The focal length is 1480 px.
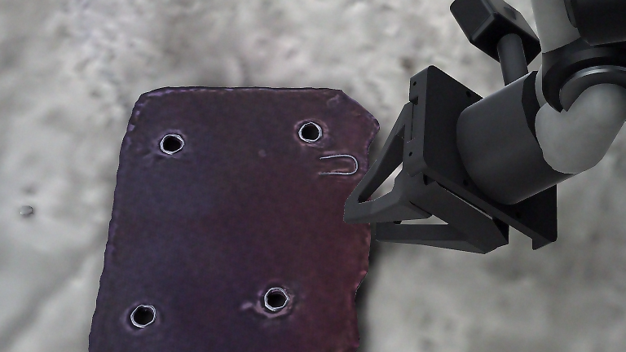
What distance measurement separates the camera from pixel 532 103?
2.425 feet

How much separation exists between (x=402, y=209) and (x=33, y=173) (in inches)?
9.61

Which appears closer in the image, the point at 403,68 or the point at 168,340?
the point at 168,340

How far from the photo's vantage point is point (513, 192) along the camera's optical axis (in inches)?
29.80

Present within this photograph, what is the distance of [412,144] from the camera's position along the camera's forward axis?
2.455ft

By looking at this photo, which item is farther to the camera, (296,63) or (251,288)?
(296,63)

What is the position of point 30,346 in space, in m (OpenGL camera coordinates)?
(-0.157, -0.095, -0.821)

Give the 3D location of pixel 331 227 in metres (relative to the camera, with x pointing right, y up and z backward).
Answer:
(0.011, -0.030, -0.850)

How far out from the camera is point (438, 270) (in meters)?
0.844

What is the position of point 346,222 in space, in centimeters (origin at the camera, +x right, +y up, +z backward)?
(1.9, -2.7, -85.2)

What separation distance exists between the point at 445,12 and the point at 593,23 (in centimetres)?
32.0

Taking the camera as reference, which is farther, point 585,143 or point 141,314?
point 141,314

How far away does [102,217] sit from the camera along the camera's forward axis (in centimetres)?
86.9

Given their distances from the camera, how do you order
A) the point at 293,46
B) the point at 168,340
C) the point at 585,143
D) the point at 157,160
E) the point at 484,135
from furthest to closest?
the point at 293,46, the point at 157,160, the point at 168,340, the point at 484,135, the point at 585,143

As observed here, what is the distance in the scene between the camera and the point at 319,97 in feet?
2.965

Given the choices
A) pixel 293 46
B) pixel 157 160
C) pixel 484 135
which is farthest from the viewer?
pixel 293 46

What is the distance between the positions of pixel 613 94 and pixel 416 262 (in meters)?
0.210

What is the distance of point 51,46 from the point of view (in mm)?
943

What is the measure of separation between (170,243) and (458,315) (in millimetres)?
169

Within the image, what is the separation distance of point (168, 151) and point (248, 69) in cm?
8.4

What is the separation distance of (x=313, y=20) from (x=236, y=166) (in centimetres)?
12.9

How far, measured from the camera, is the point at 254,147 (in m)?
0.883

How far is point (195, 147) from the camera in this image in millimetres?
884
